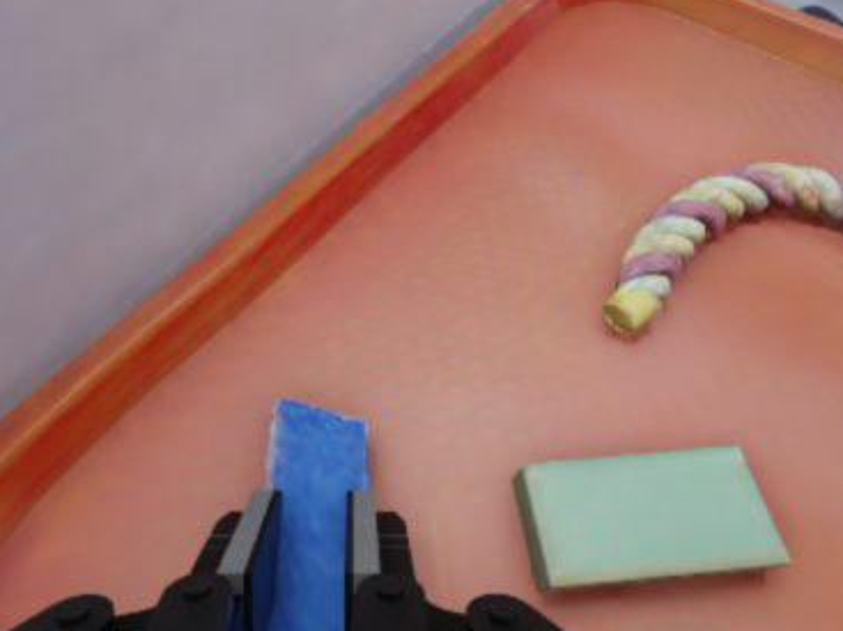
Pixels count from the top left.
Prompt: By how much, and which way, is the green block at 729,526 off to the side of the gripper? (in cm)
Response: 10.4 right

Prompt: So how far away from us is the green block at 729,526 in this picture? (in cm) Leave out the unit.
Response: 14.5

